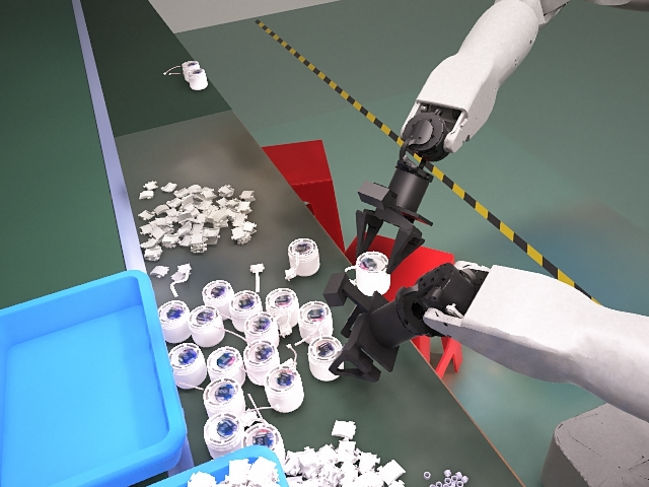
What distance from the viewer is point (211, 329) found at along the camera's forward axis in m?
0.915

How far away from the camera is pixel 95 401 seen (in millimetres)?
862

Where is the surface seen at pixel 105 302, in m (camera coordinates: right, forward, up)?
(-0.382, 0.990, -0.104)

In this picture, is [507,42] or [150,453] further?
[507,42]

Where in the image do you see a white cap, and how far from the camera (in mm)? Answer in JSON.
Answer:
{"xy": [369, 462], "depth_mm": 763}

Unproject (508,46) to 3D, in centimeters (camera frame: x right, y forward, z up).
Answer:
(30.3, 93.1, 32.5)

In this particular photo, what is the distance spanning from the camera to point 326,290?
0.758m

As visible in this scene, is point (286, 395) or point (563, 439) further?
point (563, 439)

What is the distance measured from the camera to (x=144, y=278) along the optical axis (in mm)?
973

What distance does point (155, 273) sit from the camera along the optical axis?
1.085 metres

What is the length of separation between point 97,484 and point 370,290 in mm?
460

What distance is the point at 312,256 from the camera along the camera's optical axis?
1033mm

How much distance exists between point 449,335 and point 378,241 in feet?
2.958

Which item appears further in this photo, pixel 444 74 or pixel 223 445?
pixel 444 74

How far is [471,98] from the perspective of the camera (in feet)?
2.838

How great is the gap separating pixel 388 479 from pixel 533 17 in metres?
0.785

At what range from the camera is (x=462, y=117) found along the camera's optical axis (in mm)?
865

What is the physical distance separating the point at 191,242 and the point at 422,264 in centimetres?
65.2

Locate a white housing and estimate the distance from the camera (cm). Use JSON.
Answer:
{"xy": [188, 356], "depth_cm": 86.3}
